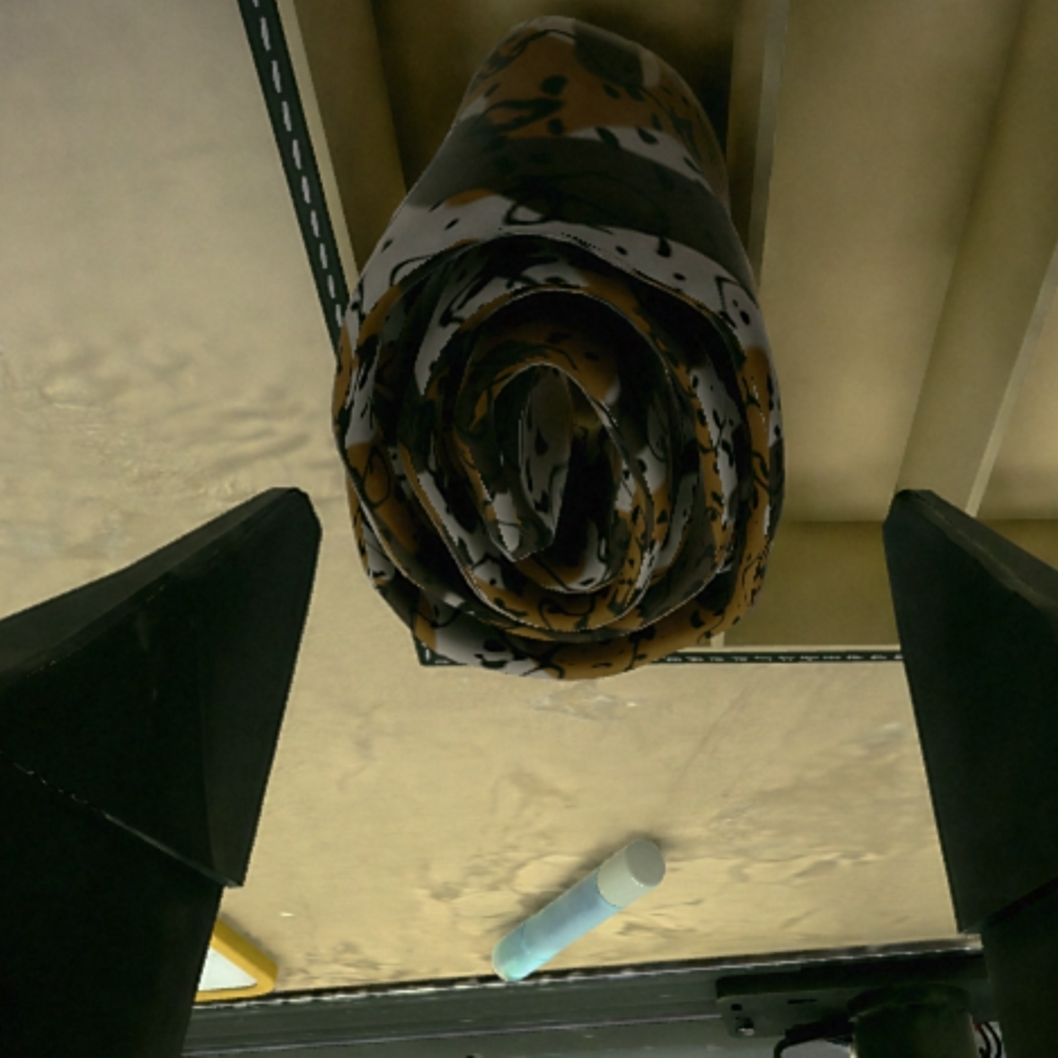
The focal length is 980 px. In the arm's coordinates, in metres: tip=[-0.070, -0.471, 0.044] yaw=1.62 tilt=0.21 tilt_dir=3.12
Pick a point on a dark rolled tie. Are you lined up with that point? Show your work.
Dark rolled tie: pixel (598, 235)
Going straight down, the gripper lands at: (611, 207)
Offset right in the image ≈ 0.000 m
Offset up in the image ≈ 0.036 m, ignoring height (the point only appears below the landing spot because of the viewpoint)
Image right, in the arm's axes = (cos(yaw), sin(yaw)) = (cos(1.62), sin(1.62)) = (-0.049, 0.999)
Image up, in the arm's axes = (-sin(yaw), cos(yaw)) = (-0.999, -0.049)
Move = offset right × image right + offset up × image up = 0.000 × (-0.049, 0.999) + 0.036 × (-0.999, -0.049) = (-0.036, -0.002) m
Target = tip + move = (-0.070, -0.471) + (-0.036, -0.002) = (-0.106, -0.473) m
Length of the move = √((-0.036)² + (-0.002)²) = 0.036 m
Lined up (within 0.02 m)? 0.036 ≥ 0.02, so no
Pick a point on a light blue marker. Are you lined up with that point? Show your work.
Light blue marker: pixel (621, 874)
Going straight down, the gripper lands at: (611, 207)
Offset right in the image ≈ -0.002 m
Offset up in the image ≈ -0.294 m
Image right, in the arm's axes = (cos(yaw), sin(yaw)) = (cos(1.62), sin(1.62)) = (-0.049, 0.999)
Image up, in the arm's axes = (-sin(yaw), cos(yaw)) = (-0.999, -0.049)
Move = offset right × image right + offset up × image up = -0.002 × (-0.049, 0.999) + (-0.294) × (-0.999, -0.049) = (0.294, 0.012) m
Target = tip + move = (-0.070, -0.471) + (0.294, 0.012) = (0.224, -0.459) m
Length of the move = √(0.294² + 0.012²) = 0.294 m
Lined up (within 0.02 m)? 0.294 ≥ 0.02, so no
